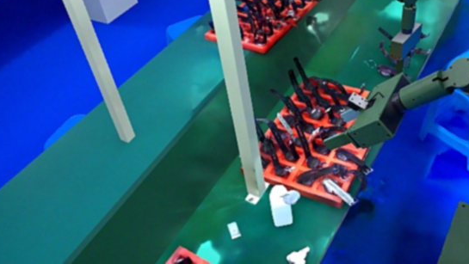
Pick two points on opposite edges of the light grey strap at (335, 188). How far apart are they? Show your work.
True span ≈ 12.5 cm
Opposite edges: (321, 180), (357, 201)
Span in pixels = √((357 - 321)² + (201 - 180)²) = 42 px
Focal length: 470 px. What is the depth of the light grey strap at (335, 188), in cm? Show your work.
Distance = focal length × true span / span in pixels = 470 × 12.5 / 42 = 139.9 cm
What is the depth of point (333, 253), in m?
2.075
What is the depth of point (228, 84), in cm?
117.1
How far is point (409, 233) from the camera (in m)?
2.090
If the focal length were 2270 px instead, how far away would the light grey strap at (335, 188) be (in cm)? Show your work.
Distance = focal length × true span / span in pixels = 2270 × 12.5 / 42 = 675.6 cm
